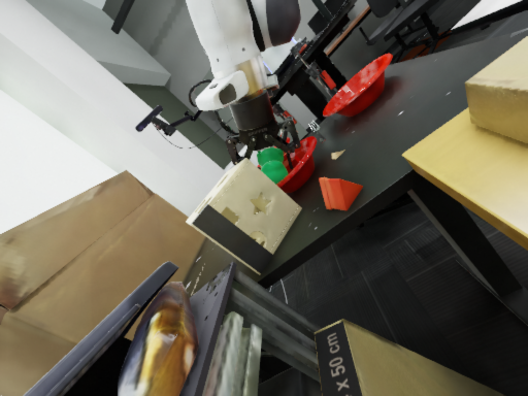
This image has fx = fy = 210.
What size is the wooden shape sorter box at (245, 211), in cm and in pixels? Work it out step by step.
Physical size ≈ 15.9 cm
Edge pixels: (213, 188), (283, 238)
Size in the image = √((283 - 213)² + (238 - 188)²) = 86 px
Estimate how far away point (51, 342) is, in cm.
40.9
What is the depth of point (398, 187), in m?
0.252
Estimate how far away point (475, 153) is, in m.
0.165
